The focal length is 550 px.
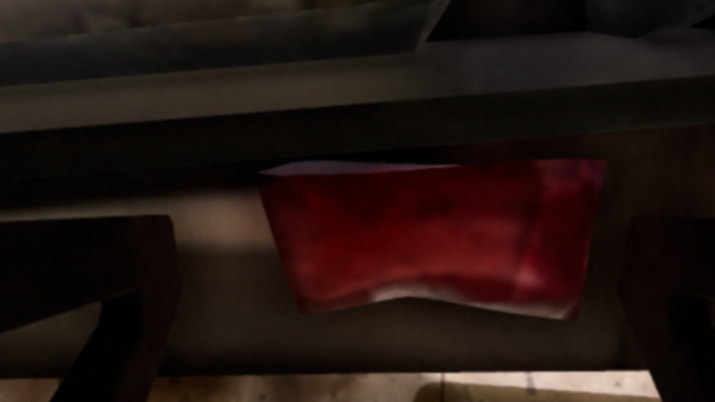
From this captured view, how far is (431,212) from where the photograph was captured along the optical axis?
78 mm

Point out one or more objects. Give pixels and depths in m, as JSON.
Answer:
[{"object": "small red block", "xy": [334, 233], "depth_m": 0.074}]

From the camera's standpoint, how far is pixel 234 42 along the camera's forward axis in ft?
0.25

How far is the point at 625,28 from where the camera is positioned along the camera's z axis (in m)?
0.09

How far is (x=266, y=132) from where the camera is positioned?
0.171 ft

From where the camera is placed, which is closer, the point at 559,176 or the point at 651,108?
the point at 651,108

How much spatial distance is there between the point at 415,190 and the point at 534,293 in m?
0.03

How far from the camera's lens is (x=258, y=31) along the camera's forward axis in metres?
0.07

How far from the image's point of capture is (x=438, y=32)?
102mm

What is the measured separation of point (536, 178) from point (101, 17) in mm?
58

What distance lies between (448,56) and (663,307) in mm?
48

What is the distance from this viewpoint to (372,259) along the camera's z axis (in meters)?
0.08

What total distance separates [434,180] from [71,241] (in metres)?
0.04

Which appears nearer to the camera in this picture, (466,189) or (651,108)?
(651,108)

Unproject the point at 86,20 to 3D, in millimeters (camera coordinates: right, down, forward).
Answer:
(-32, -21, 65)

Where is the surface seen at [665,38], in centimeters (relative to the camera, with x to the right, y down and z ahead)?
(4.7, -2.5, 8.2)

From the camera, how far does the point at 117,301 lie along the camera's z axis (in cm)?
7.6
